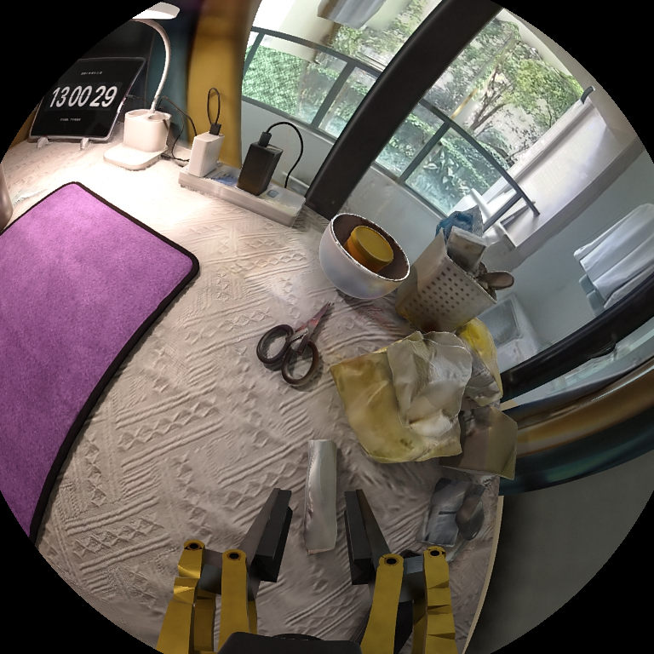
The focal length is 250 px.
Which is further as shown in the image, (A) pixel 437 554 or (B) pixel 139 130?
(B) pixel 139 130

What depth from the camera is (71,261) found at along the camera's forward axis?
0.158m

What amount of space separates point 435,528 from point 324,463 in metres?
0.161

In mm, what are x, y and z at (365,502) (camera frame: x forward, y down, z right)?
(122, 104, 23)

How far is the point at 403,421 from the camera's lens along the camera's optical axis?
0.207 m

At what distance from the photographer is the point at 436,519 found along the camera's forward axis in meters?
0.190

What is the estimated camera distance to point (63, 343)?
13.0 centimetres

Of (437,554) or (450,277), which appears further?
(450,277)

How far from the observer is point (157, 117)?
24.5cm

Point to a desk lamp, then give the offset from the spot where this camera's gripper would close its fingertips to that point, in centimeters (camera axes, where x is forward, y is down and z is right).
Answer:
(143, 122), offset (8.4, -43.6, -28.0)

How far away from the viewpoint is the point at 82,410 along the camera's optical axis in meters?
0.120

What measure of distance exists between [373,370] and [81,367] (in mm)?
252

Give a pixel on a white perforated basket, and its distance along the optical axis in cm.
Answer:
(445, 306), 29.9 cm

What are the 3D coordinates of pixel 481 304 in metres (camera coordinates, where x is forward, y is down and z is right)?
(0.276, -0.028, 0.195)

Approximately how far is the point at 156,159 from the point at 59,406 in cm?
38.9

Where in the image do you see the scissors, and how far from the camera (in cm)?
(298, 347), 24.0 cm

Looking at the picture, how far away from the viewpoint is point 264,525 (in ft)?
0.317

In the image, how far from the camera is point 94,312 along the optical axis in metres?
0.157

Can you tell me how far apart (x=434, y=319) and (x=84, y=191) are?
1.725ft

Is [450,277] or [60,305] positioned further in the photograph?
[450,277]
